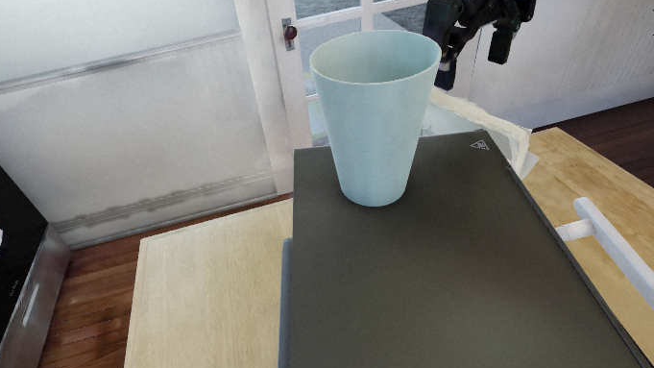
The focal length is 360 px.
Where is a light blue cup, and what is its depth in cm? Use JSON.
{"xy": [362, 85], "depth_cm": 22.4}
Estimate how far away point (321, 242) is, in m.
0.293
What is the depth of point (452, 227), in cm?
28.5
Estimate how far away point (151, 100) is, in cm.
149.3
